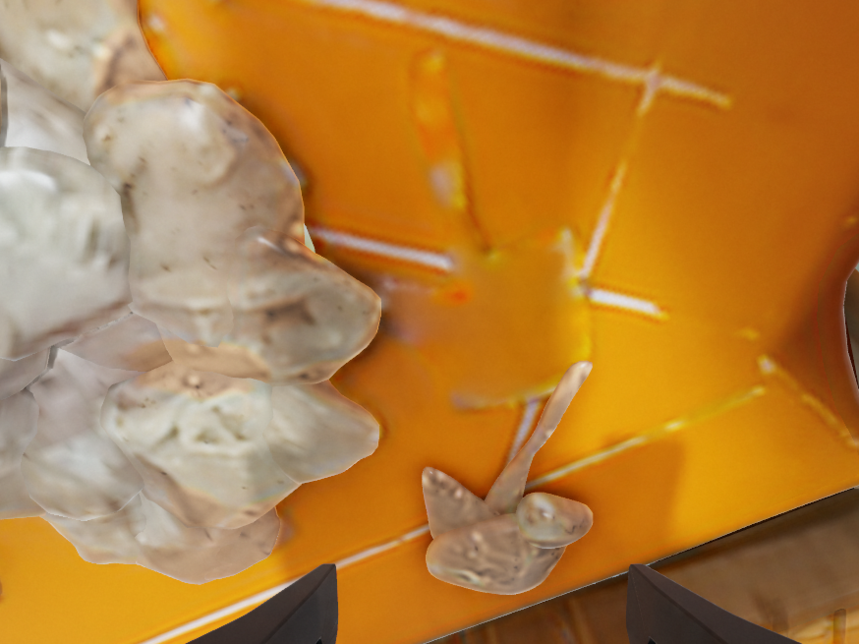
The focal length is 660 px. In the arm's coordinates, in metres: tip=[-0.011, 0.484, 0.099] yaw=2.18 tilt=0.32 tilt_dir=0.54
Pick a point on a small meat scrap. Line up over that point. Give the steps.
Small meat scrap: pixel (481, 550)
Where the gripper would land: (481, 443)
Offset right in the image ≈ 0.000 m
Offset up in the image ≈ -0.029 m
Image right, in the arm's axes = (cos(yaw), sin(yaw)) = (cos(2.18), sin(2.18)) = (-0.572, 0.820)
Image up, in the arm's axes = (-sin(yaw), cos(yaw)) = (-0.820, -0.572)
Move = offset right × image right + offset up × image up = 0.000 × (-0.572, 0.820) + (-0.029) × (-0.820, -0.572) = (0.024, 0.017) m
Goal = tip + move = (-0.011, 0.484) + (0.024, 0.017) = (0.013, 0.501) m
Length of the move = √(0.024² + 0.017²) = 0.029 m
Lined up before moving (within 0.02 m)? 0.029 ≥ 0.02, so no
